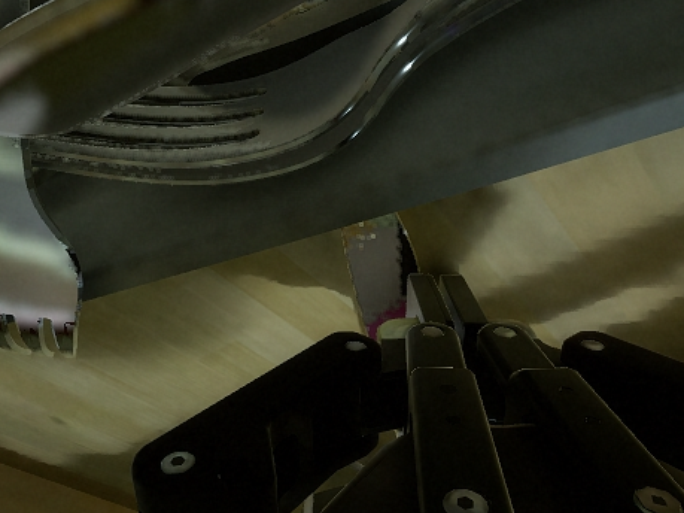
**Question:** Give me the depth of the silver fork at 17,255. Round it.
**Answer:** 10 cm

**Question:** i need the depth for point 403,140
Round it.
**Answer:** 9 cm

**Question:** Point 149,460 or point 321,354: which one is nearer the camera?
**Answer:** point 149,460

**Question:** What distance is point 401,346 from the camera at? Round it.
**Answer:** 13 cm

**Question:** hey which is further back, point 625,5 or point 453,284
**Answer:** point 453,284

**Question:** Estimate depth: point 443,184. Round it.
**Answer:** 9 cm

